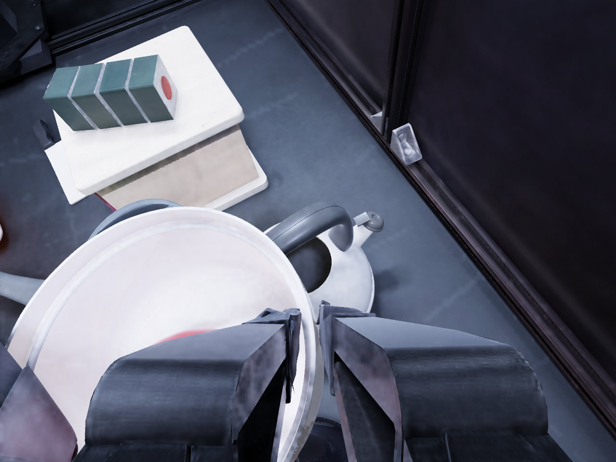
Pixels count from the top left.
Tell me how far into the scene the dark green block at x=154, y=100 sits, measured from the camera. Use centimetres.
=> 28.4 centimeters
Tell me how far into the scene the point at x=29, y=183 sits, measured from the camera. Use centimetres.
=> 43.7 centimeters
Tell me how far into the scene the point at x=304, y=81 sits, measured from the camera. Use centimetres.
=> 46.8 centimeters
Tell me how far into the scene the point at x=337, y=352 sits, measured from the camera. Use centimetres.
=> 9.4 centimeters
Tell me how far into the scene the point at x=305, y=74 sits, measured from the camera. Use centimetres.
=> 47.4 centimeters
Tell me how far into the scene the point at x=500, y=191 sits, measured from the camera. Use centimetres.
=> 29.1 centimeters
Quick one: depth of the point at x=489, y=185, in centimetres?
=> 30.0 centimeters
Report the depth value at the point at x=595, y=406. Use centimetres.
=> 26.9 centimeters
